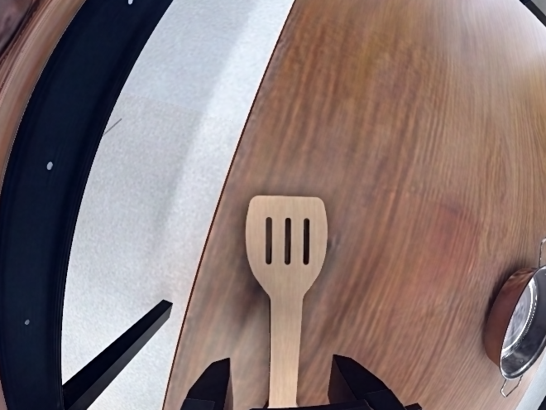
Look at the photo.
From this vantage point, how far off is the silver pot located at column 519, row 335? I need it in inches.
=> around 6 in
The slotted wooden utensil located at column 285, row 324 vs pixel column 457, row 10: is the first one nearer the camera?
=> yes
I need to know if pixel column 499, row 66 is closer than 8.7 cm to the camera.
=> no
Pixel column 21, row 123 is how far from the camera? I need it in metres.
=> around 0.13 m
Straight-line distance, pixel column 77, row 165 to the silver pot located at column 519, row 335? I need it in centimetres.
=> around 48 cm
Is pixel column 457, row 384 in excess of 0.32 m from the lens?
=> no
